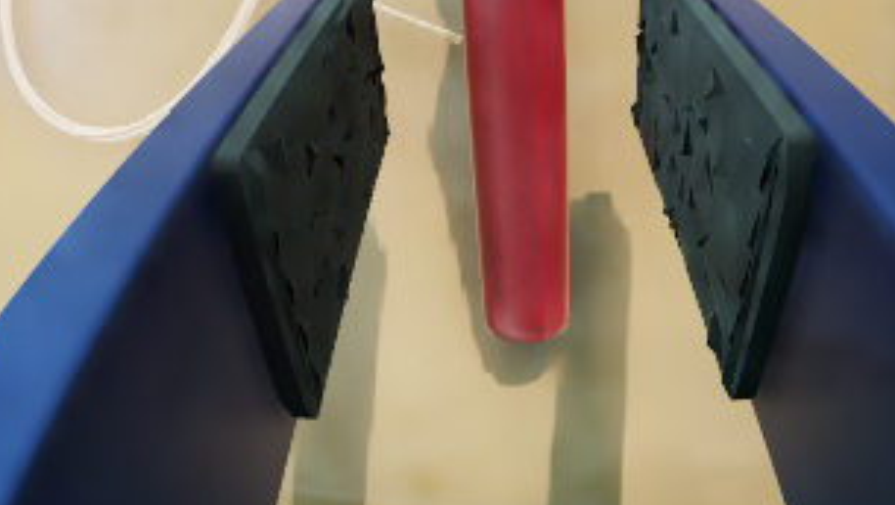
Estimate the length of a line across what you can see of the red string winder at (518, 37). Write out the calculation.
True size ≈ 1.3 cm
Opposite edges: (464, 38), (566, 37)
Size in the image = √((566 - 464)² + (38 - 37)²) = 102 px
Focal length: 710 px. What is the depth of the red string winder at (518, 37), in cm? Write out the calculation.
Depth = focal length · true size / size in the image = 710 · 1.3 / 102 = 9.0 cm
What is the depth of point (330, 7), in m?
0.07
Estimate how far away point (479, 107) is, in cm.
9.4
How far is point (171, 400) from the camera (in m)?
0.03
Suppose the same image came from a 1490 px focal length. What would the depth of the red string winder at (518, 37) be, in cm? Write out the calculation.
Depth = focal length · true size / size in the image = 1490 · 1.3 / 102 = 19.0 cm
